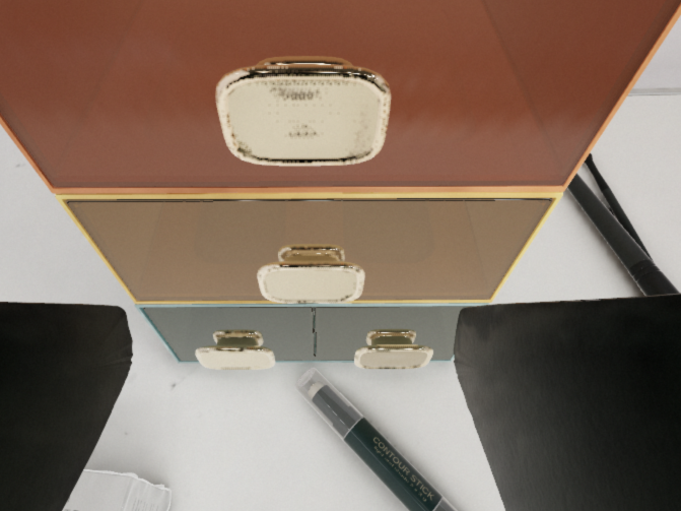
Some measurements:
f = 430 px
Which is more close to camera, the black powder brush near (656, 281) or the black makeup pen near (384, 461)?
Options: the black makeup pen | the black powder brush
the black makeup pen
Compare the depth of the point at (644, 88) and the point at (468, 469); which is closer to the camera?
Options: the point at (468, 469) | the point at (644, 88)
the point at (468, 469)
What depth would a depth sensor at the camera report for the point at (141, 397)?
Options: 24.4 cm | 11.7 cm | 106.2 cm | 50.9 cm
24.4 cm
Which is closer: the point at (90, 342), the point at (404, 340)?
Options: the point at (404, 340) | the point at (90, 342)
the point at (90, 342)
Distance of the point at (587, 168) from camera < 20 cm?
Options: No | Yes
No
Depth estimate for the point at (638, 186), please.
Options: 51.3 cm | 35.0 cm | 23.9 cm
35.0 cm
